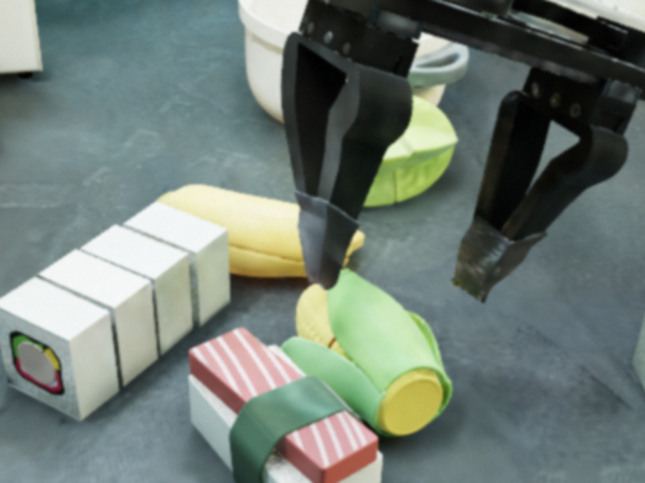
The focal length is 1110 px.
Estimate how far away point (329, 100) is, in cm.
36.2
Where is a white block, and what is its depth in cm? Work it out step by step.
Location: (211, 243)
Edge pixels: (156, 202), (229, 302)
Span in the image = sqrt((229 - 156)^2 + (302 - 202)^2) = 124 px
Real span ≈ 4.9 cm
Distance = focal length * real span / span in the image = 1110 * 4.9 / 124 = 43.9 cm
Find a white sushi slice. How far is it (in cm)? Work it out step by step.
Location: (170, 328)
Edge pixels: (113, 225), (191, 329)
Span in the image = sqrt((191 - 113)^2 + (329 - 225)^2) = 130 px
Real span ≈ 5.0 cm
Distance = focal length * real span / span in the image = 1110 * 5.0 / 130 = 42.7 cm
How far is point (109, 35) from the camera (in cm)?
64.6
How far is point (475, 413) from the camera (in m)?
0.426
